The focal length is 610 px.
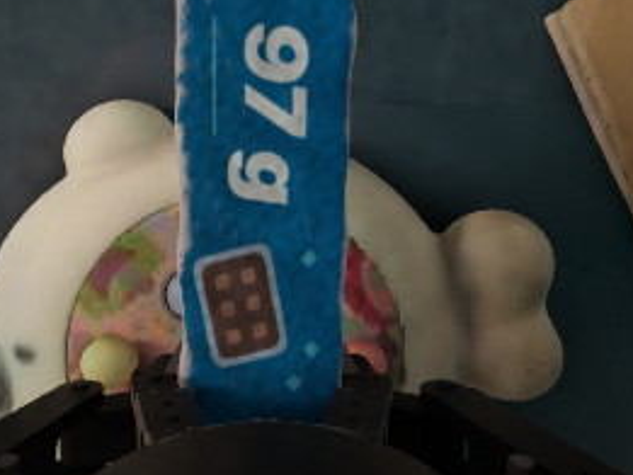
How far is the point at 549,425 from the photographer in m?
0.32

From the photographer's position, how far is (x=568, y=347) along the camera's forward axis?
0.32m

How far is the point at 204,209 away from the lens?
155mm

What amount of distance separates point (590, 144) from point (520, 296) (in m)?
0.10

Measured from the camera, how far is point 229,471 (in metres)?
0.06

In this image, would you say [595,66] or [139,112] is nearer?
[139,112]

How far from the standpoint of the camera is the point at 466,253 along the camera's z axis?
268 mm

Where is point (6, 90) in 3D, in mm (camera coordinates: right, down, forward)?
(-145, -68, 275)

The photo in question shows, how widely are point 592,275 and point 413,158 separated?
0.352ft

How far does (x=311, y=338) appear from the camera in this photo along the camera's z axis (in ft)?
0.53

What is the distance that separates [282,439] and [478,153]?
0.26 metres

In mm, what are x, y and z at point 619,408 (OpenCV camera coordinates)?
(154, 88, 325)

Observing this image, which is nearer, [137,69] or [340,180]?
[340,180]

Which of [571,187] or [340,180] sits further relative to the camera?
[571,187]

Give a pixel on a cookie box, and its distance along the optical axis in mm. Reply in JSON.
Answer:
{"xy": [289, 49], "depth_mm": 153}

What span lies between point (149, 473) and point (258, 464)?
0.041ft

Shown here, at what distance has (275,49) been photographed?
0.502 ft

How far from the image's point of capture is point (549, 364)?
258 millimetres
